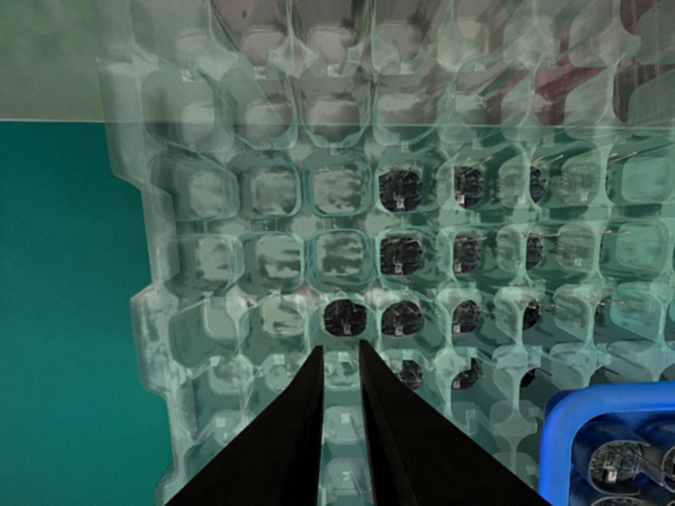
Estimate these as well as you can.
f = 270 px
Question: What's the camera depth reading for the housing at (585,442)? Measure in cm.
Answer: Approx. 11.1 centimetres

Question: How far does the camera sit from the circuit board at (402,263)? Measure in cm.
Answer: Approx. 13.5 centimetres

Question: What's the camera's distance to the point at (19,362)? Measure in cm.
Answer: Approx. 14.6 centimetres

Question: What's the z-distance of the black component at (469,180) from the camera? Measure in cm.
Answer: Approx. 13.1 centimetres

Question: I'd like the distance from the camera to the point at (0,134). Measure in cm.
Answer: Approx. 13.2 centimetres

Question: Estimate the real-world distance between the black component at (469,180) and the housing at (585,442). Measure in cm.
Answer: Approx. 12.3 centimetres

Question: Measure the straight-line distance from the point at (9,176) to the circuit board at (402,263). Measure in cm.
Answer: Approx. 20.4 centimetres

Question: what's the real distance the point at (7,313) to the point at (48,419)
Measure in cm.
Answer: Approx. 6.4 centimetres

